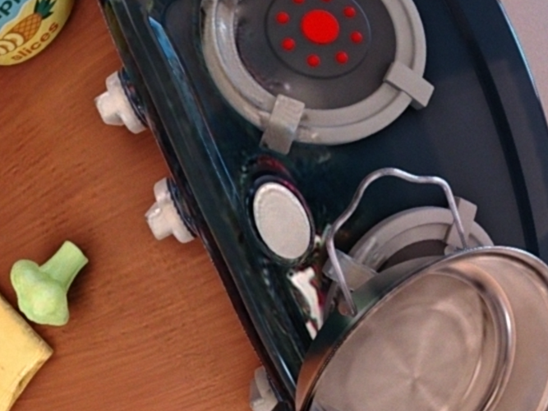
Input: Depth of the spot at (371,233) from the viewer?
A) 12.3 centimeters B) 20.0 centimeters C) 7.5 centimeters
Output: A
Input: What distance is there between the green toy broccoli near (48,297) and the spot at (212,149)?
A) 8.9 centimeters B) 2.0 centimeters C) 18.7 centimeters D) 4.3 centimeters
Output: A
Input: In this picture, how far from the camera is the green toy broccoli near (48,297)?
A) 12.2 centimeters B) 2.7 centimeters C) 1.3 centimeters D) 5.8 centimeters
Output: A
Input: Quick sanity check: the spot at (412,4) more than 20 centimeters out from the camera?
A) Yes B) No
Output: B
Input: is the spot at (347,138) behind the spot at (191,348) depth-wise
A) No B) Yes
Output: A
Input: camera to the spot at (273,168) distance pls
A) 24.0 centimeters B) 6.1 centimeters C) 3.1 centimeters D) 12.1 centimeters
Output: D
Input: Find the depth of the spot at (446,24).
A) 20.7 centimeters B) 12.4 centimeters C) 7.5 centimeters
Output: B
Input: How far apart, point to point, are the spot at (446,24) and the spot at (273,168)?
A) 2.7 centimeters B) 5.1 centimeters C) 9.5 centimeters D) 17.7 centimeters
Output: C
